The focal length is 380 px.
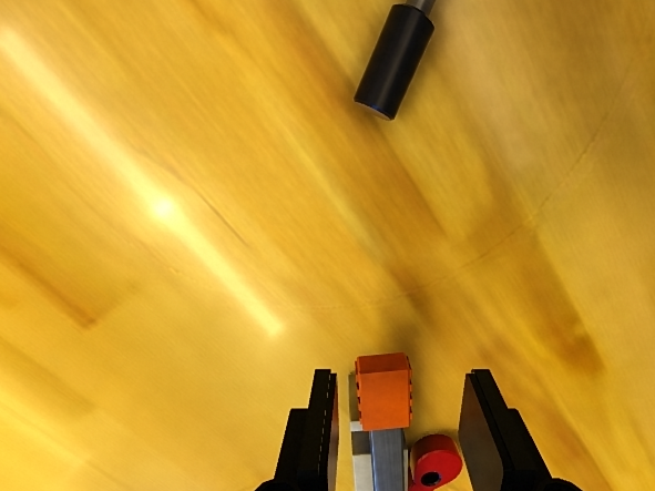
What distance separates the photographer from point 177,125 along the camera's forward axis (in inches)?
6.67

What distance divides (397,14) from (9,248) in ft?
0.641

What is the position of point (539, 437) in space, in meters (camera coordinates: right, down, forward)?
(0.136, 0.123, 0.225)

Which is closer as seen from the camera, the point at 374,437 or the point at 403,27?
the point at 403,27

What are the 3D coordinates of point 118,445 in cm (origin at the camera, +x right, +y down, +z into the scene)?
(-12.2, 11.8, 23.0)

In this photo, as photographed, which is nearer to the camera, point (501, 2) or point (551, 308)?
point (501, 2)

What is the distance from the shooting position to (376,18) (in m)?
0.154

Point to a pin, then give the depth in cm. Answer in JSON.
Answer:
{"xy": [379, 98], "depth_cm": 14.3}

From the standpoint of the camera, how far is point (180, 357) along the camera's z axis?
20.8 cm

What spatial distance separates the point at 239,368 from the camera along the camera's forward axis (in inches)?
8.27

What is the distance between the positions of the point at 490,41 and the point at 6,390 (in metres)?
0.293

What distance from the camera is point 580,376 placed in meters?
0.208

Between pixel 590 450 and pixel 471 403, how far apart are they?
0.194 m

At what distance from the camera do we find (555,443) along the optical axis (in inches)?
8.91

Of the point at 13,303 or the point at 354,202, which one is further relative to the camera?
the point at 13,303

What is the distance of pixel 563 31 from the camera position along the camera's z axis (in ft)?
0.500

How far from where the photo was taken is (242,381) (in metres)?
0.213

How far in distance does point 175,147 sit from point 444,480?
234 millimetres
